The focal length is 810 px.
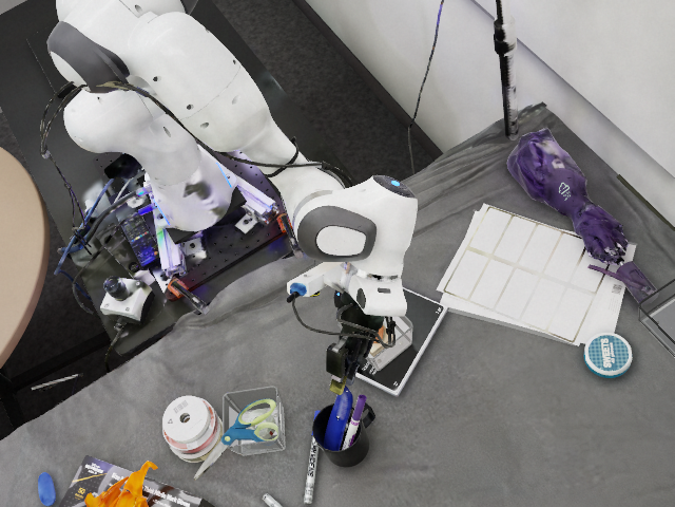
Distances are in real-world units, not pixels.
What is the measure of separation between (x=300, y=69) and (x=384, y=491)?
1.897m

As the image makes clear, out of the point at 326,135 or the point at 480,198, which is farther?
the point at 326,135

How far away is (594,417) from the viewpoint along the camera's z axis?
135.3cm

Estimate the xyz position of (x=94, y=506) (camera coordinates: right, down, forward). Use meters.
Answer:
(-0.411, 0.427, 1.363)

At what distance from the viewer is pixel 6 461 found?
152.0 cm

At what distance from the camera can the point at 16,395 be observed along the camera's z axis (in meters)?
2.433

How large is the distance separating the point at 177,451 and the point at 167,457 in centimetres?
3.5

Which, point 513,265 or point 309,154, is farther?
point 309,154

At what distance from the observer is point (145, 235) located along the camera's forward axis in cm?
169.5

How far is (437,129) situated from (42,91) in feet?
3.633

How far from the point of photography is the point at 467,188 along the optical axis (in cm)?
164.3

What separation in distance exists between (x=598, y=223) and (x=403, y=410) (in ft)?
1.607

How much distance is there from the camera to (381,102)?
275.5 centimetres

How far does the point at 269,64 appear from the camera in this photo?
2.952 meters

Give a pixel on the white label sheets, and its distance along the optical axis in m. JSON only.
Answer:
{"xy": [531, 260], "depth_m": 1.524}

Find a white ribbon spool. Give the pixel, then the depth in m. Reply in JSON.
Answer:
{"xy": [175, 425], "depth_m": 1.419}

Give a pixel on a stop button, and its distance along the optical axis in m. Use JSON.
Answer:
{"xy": [119, 299], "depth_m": 1.580}

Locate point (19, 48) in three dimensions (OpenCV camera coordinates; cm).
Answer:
(-84.2, -54.3, 213.6)

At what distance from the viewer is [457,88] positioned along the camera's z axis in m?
2.095

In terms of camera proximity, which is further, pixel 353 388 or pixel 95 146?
pixel 353 388
